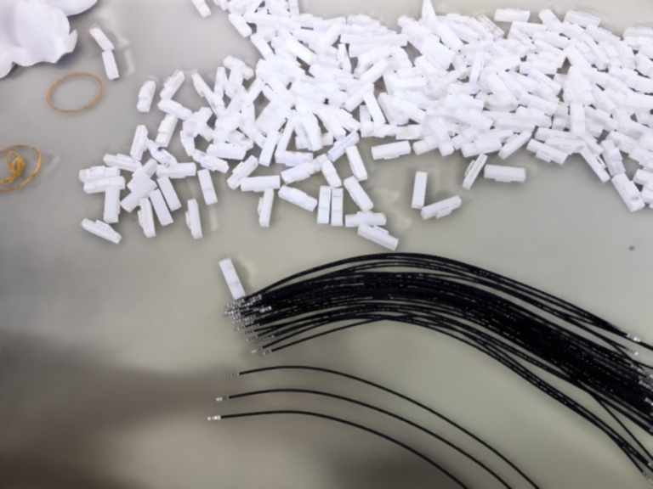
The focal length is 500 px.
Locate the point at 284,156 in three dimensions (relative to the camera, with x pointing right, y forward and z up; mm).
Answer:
(-31, 371, 66)

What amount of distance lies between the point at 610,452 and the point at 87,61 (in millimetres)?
487

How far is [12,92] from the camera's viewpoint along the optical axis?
42.0cm

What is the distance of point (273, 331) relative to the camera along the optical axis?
32.0 cm

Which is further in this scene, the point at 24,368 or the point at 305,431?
the point at 24,368

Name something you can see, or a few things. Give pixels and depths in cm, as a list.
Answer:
- white connector housing (233, 277): 32.9 cm

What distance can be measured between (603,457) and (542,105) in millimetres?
249

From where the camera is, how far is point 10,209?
368 millimetres

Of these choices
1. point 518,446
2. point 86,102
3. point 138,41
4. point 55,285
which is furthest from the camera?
point 138,41

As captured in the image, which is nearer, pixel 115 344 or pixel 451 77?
pixel 115 344

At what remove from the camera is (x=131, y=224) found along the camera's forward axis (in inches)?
14.13

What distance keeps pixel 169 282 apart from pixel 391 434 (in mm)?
174

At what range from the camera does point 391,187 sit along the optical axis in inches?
14.45

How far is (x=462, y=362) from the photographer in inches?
12.11

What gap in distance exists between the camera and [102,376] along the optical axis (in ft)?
1.017

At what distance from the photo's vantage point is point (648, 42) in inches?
16.28

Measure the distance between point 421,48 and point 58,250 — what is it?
325 mm

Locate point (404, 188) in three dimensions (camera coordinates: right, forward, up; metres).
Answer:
(0.057, 0.366, 0.042)
